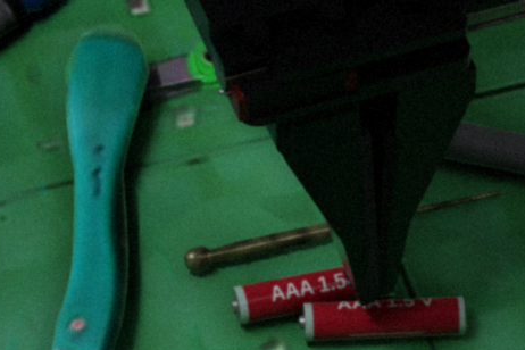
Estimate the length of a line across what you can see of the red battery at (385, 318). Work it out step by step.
Actual span: about 4.4 cm
Endpoints: (298, 322), (465, 315)
Span in the image = sqrt((465 - 298)^2 + (322 - 315)^2) = 167 px
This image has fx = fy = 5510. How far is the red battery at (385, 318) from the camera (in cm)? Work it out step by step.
Distance from the camera = focal length * actual span / span in the image = 5510 * 4.4 / 167 = 145.2 cm
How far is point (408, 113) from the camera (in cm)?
138.2
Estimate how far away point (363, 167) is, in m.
1.391
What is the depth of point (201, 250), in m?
1.459
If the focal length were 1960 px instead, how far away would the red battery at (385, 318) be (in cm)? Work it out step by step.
Distance from the camera = focal length * actual span / span in the image = 1960 * 4.4 / 167 = 51.6 cm
